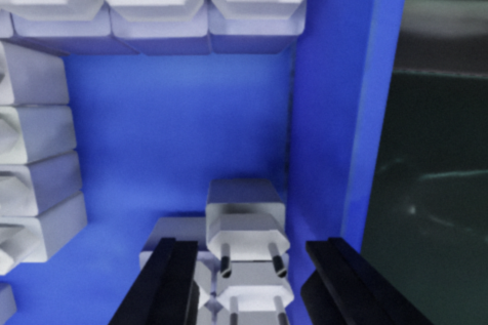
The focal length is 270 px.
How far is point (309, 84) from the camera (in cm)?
12.7
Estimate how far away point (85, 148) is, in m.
0.159
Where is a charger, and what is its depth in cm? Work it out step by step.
Location: (250, 213)
Endpoints: (206, 229), (283, 227)
Size in pixels = √((283 - 206)² + (229 - 227)²) = 77 px
Physical size ≈ 3.6 cm
Depth = focal length × physical size / size in pixels = 270 × 3.6 / 77 = 12.6 cm
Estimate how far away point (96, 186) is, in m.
0.166
